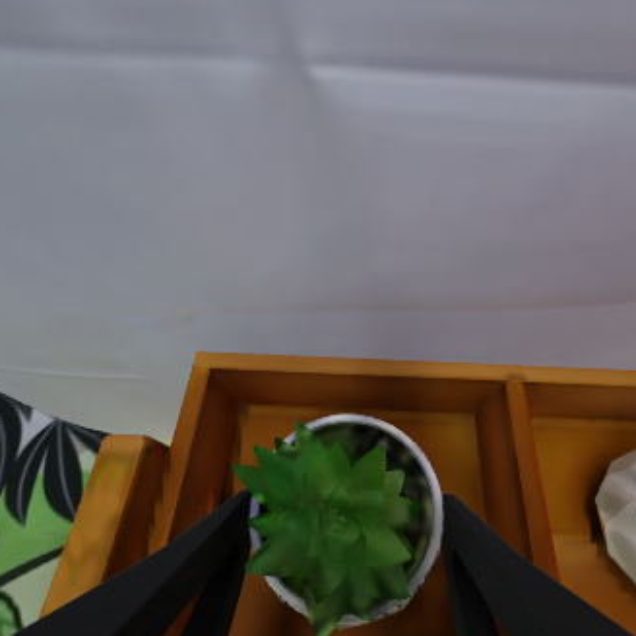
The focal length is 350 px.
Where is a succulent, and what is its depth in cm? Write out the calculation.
Pixel: (307, 524)
Opposite edges: (303, 424), (377, 620)
Apparent size = √((377 - 303)² + (620 - 424)²) = 210 px
Real size ≈ 5.3 cm
Depth = focal length × real size / apparent size = 350 × 5.3 / 210 = 8.8 cm
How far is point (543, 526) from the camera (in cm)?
12.2
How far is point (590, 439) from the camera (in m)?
0.178
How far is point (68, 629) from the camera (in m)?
0.050
